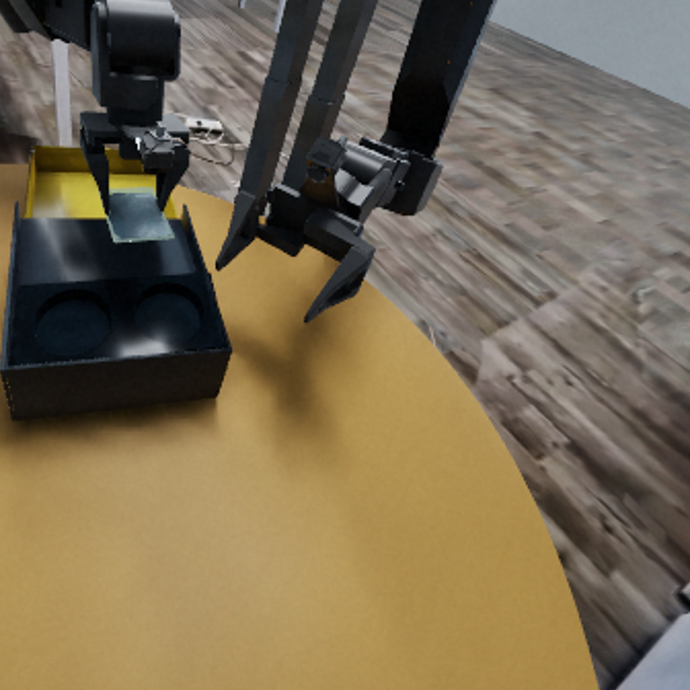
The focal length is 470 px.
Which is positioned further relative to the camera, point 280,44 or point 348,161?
point 280,44

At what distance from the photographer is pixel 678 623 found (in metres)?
1.491

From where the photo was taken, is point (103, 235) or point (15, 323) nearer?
point (15, 323)

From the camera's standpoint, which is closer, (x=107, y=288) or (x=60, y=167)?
(x=107, y=288)

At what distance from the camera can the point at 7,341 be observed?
13.58 inches

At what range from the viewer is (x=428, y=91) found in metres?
0.689

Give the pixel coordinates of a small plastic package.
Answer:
[150,222]

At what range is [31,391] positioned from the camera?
36.1 centimetres

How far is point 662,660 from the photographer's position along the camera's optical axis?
1339mm

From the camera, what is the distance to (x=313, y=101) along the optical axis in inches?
33.21

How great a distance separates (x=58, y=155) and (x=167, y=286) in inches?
14.07

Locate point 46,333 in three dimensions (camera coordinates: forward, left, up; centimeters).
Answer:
(38.6, 28.2, 0.7)

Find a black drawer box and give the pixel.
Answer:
(140, 329)

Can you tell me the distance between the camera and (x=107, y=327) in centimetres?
41.7

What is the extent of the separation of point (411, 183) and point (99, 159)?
17.29 inches

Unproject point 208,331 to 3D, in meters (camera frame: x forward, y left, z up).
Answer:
(0.445, 0.139, 0.012)

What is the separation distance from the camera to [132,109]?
1.272 feet

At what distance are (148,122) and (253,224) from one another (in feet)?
0.479

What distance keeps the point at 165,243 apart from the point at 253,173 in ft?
1.660
